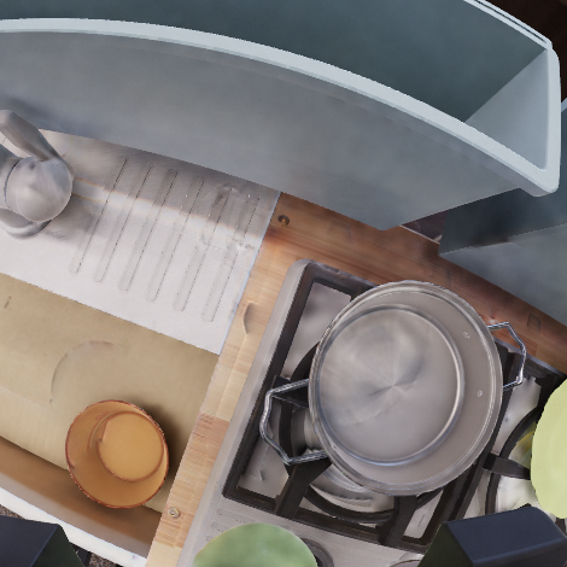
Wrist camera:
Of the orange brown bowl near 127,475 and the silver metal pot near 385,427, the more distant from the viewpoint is the orange brown bowl.
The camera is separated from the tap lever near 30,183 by 17.2 cm.
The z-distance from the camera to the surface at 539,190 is 7.6 cm.
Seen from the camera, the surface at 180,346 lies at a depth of 31.2 cm.
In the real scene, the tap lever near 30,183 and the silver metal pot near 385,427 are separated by 22.2 cm, point to point.
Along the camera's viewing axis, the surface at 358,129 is 9.7 cm out.
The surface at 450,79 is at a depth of 11.5 cm.
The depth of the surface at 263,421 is 16.3 cm.
